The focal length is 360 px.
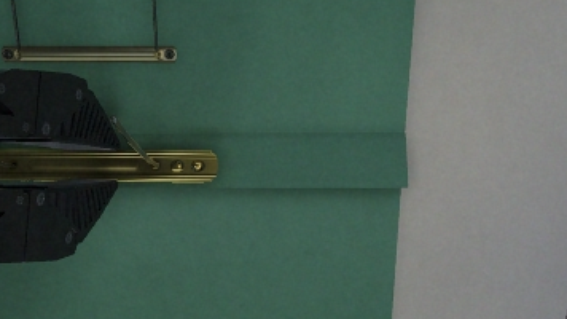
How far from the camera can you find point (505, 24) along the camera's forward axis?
0.659 ft

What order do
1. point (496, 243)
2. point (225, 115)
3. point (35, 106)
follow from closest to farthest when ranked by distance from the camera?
point (35, 106) → point (225, 115) → point (496, 243)

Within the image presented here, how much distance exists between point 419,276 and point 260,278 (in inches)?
3.90

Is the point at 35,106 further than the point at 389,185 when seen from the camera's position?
No

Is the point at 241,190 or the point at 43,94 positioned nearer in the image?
the point at 43,94

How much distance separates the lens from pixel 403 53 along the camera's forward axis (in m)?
0.20

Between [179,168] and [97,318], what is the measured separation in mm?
128

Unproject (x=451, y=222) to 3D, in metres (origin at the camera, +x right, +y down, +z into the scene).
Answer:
(0.099, 0.036, 0.234)

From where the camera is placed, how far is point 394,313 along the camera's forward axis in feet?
0.83

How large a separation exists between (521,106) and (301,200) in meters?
0.13

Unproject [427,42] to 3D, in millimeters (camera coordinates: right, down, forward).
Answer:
(77, -65, 201)

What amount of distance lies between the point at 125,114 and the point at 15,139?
0.249 ft

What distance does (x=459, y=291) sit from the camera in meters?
0.25

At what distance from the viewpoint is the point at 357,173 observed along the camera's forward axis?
212 mm

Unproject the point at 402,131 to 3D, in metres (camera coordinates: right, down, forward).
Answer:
(0.066, -0.017, 0.214)

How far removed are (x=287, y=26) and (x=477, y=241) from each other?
0.17 meters

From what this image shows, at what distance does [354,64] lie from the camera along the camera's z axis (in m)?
0.20

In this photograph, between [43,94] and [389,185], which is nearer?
[43,94]

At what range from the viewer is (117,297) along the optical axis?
0.779ft

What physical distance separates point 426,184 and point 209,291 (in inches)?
5.86

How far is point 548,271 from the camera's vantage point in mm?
248

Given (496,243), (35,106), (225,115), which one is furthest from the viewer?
(496,243)

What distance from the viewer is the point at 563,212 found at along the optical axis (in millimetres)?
236
